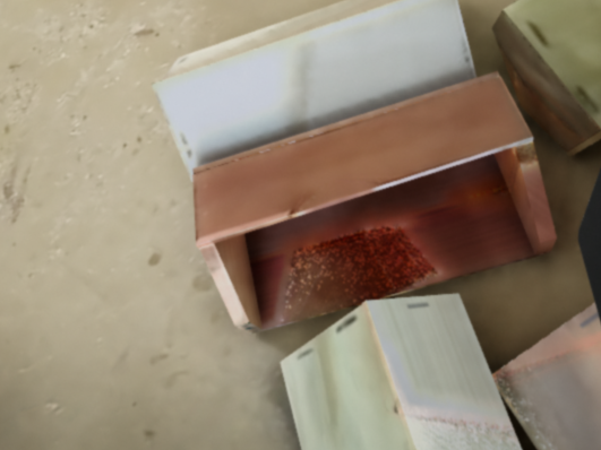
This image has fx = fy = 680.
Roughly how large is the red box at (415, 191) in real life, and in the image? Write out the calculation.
Actual size ≈ 12.2 cm
Edge pixels: (200, 250), (537, 158)
Size in the image = √((537 − 200)² + (250 − 158)²) = 349 px
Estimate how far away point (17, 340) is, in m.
0.304
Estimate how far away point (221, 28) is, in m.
0.346
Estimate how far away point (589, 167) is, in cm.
26.7
